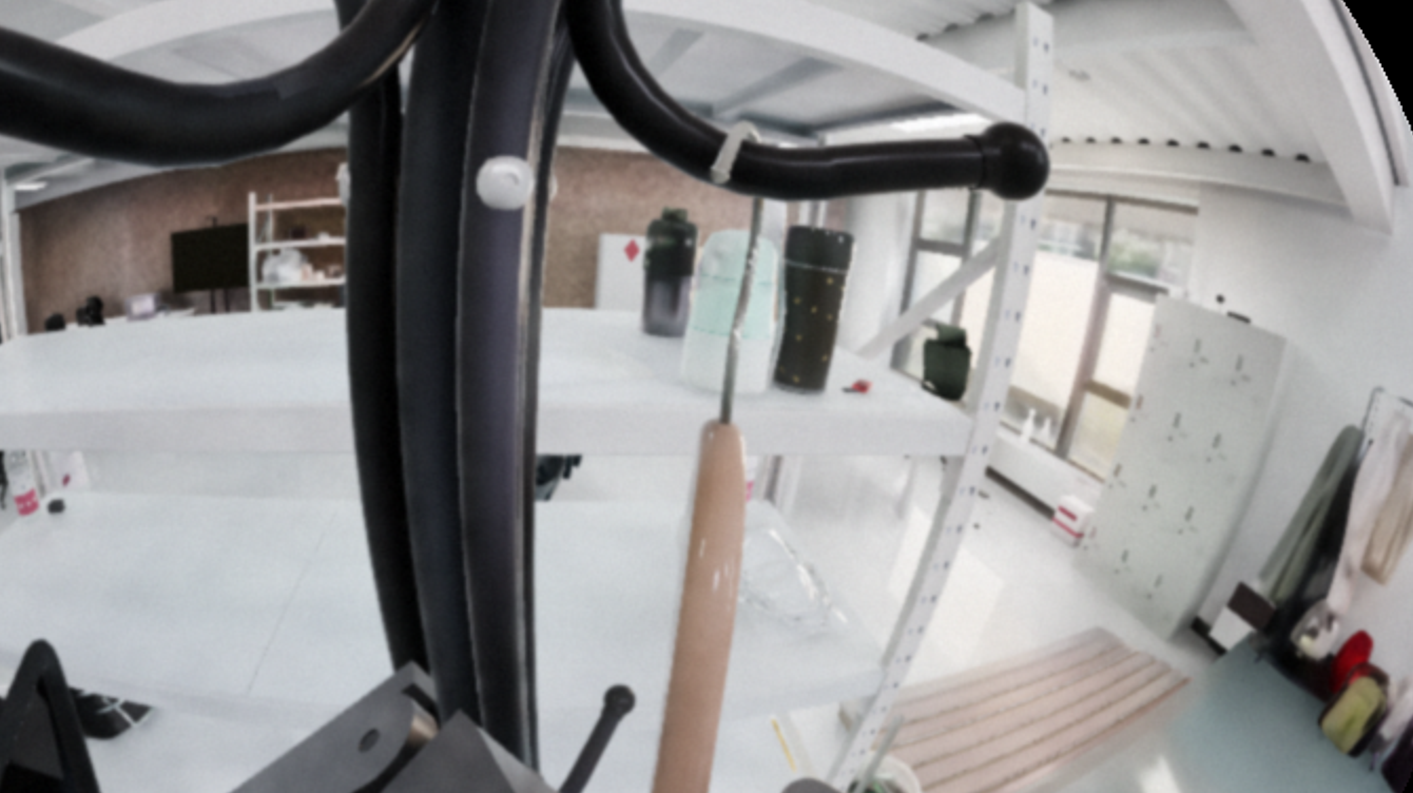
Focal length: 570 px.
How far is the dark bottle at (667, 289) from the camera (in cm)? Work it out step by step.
Real size ≈ 20.3 cm
Endpoints: (663, 337), (675, 209)
Size in pixels = sqrt((675 - 663)^2 + (337 - 209)^2) = 129 px
Distance from the camera = focal length * real size / size in pixels = 570 * 20.3 / 129 = 89.7 cm
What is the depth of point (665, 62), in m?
0.607
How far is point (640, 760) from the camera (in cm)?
107.9
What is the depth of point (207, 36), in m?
0.321
